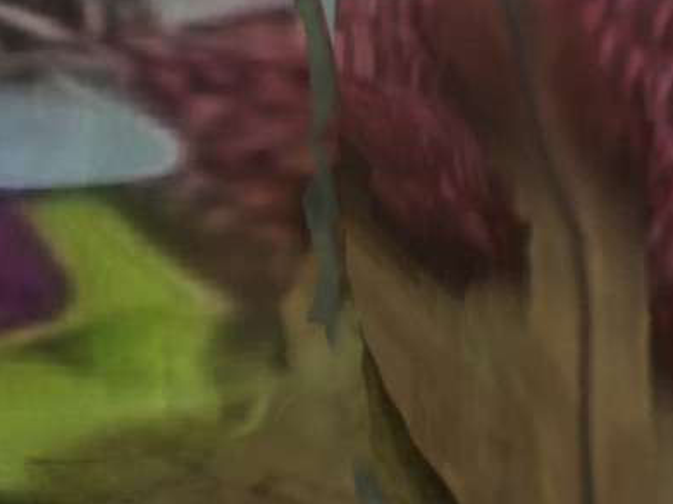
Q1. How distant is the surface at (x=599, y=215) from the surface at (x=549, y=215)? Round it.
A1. Close to 0.03 meters.

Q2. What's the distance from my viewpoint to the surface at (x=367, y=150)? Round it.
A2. Estimated at 0.65 meters.

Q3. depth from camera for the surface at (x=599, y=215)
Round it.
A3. Depth: 0.46 meters.

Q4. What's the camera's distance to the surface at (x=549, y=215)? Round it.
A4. 0.49 meters, roughly.

